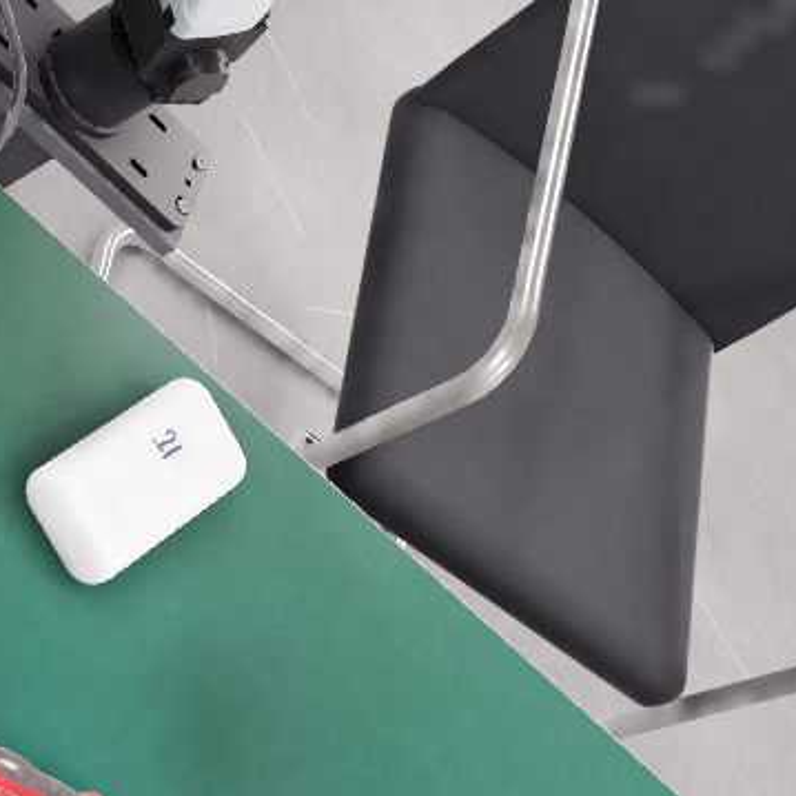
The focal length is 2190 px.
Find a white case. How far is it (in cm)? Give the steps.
Position in the image: (85, 493)
Edge pixels: (102, 427), (171, 531)
Size in the image = sqrt((171 - 102)**2 + (531 - 427)**2) = 125 px
True size ~ 7.0 cm
Distance = focal length * true size / size in the image = 2190 * 7.0 / 125 = 122.6 cm
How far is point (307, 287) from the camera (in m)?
2.583
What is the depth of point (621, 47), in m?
1.993
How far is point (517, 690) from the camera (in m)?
1.429
